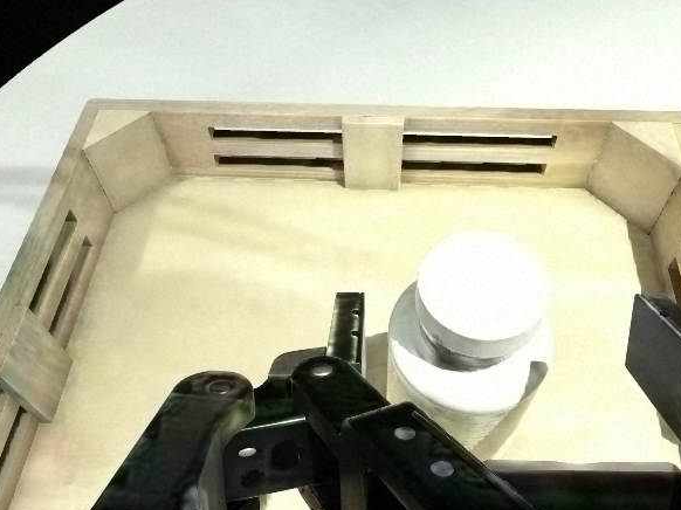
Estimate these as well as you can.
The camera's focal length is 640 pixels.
<question>Looking at the white lid, how wide is it?</question>
<answer>39 mm or so.</answer>
<question>Estimate the distance from the camera to the white lid.</question>
<answer>Maybe 189 mm.</answer>
